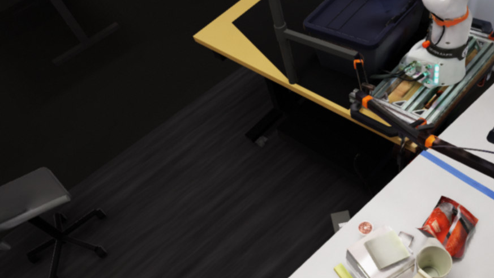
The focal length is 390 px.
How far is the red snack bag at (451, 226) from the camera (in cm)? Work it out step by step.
Actual size ≈ 11.3 cm
Opposite edges: (432, 211), (467, 239)
Apparent size = sqrt((467 - 432)^2 + (239 - 211)^2) = 45 px
Distance = focal length * actual size / apparent size = 390 * 11.3 / 45 = 97.9 cm
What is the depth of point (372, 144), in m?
1.974
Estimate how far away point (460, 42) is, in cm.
119.3
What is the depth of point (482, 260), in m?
1.009
